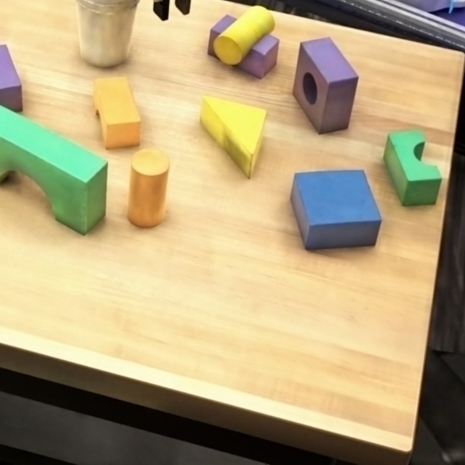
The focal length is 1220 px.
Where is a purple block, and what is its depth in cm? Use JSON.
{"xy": [325, 64], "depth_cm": 133.7}
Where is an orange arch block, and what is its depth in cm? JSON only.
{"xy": [115, 96], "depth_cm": 132.8}
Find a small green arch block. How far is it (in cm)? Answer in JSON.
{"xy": [409, 179], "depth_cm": 126.3}
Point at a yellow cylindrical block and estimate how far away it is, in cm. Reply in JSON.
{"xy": [227, 47], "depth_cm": 141.0}
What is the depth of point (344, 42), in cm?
149.9
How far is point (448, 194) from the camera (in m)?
2.721
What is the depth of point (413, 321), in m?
1.167
